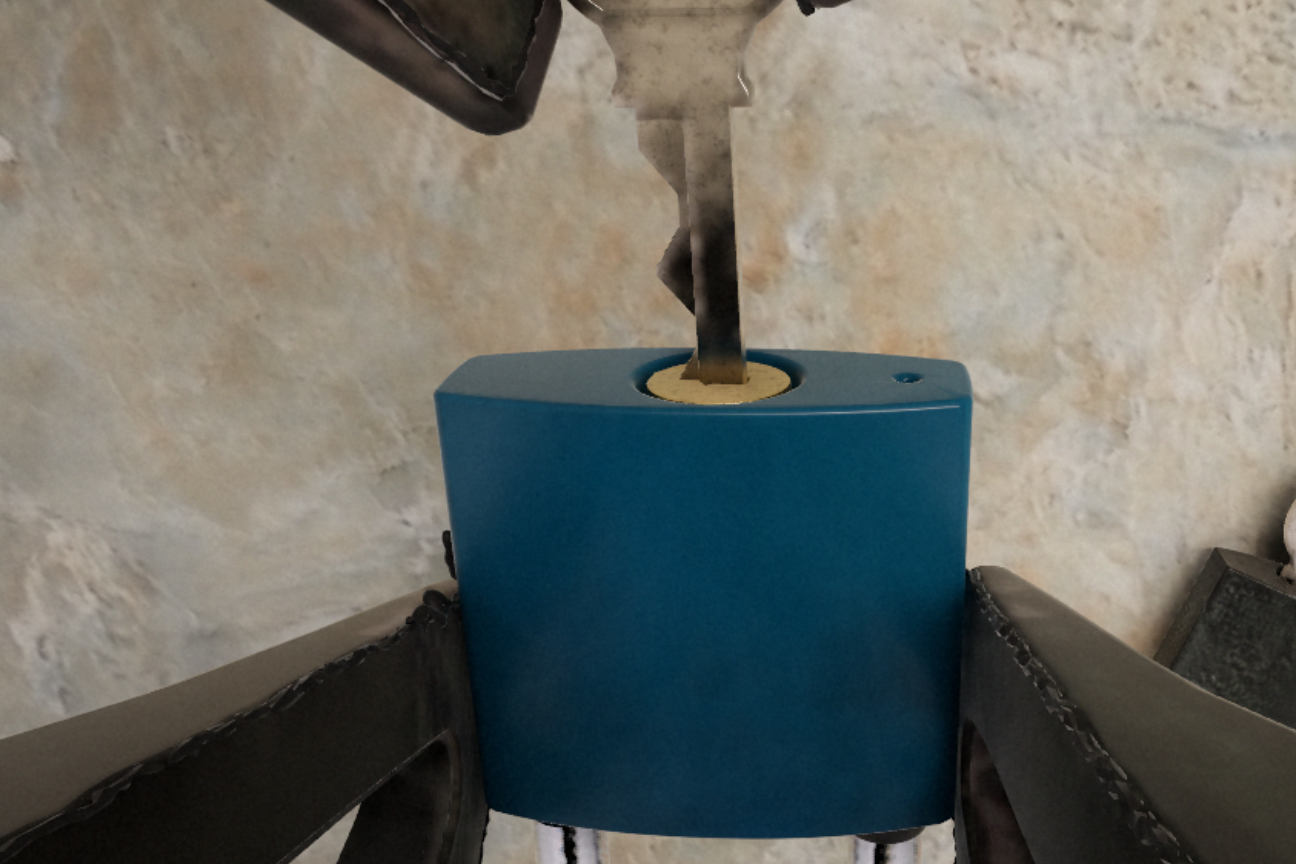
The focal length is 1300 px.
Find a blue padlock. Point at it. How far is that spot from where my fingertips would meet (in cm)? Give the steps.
Where the fingertips would meet: pixel (723, 638), depth ≈ 10.6 cm
Blue padlock: pixel (614, 637), depth ≈ 9.2 cm
Forward = object depth − fingertip depth = 9.2 − 10.6 = -1.4 cm
Right of the fingertips ≈ -0.7 cm
Down from the fingertips ≈ -0.1 cm
Total distance = √(forward² + right² + down²) = √((-1.4)² + (-0.7)² + (-0.1)²) = 1.6 cm
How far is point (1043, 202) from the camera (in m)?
0.177
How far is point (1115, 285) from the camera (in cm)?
18.2
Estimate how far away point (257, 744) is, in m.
0.063
